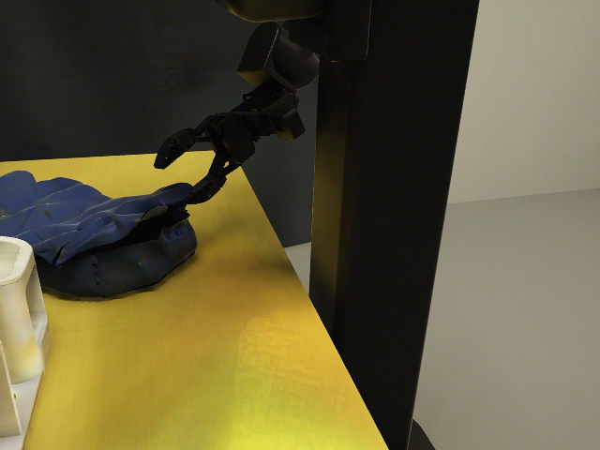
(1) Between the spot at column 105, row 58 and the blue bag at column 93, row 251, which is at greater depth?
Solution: The spot at column 105, row 58
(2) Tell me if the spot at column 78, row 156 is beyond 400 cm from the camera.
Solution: No
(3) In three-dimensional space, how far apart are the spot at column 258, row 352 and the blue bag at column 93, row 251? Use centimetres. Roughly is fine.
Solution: 39 cm
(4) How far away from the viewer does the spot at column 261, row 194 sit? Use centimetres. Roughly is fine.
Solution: 235 cm
